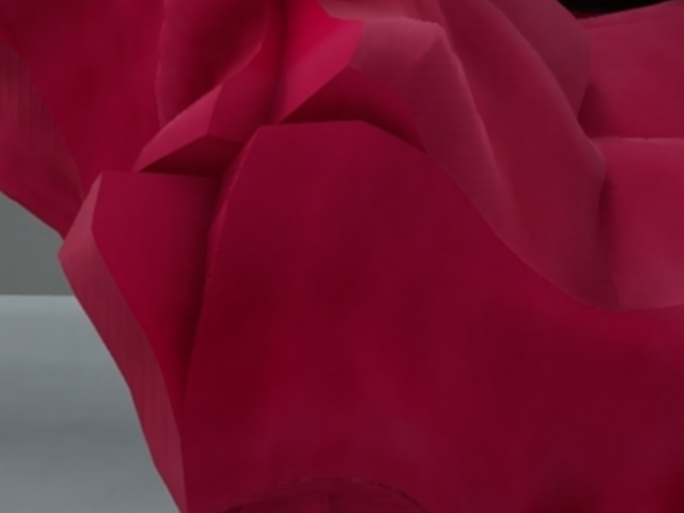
Operator: What distance separates the surface at <341, 355> from the camera?
Robot: 36.5 cm
Operator: What's the depth of the surface at <213, 509> in this frame?
Robot: 36.2 cm
Operator: Estimate the real-world distance between the surface at <513, 234> and the surface at <341, 355>.
Robot: 3.1 cm
Operator: If I'm looking through this camera, how far away is the surface at <657, 2>?
Robot: 45.1 cm
Operator: For the log: distance between the surface at <111, 329> and the surface at <469, 251>?
Robot: 3.8 cm
Operator: Find the depth of the surface at <111, 329>.
Robot: 37.1 cm
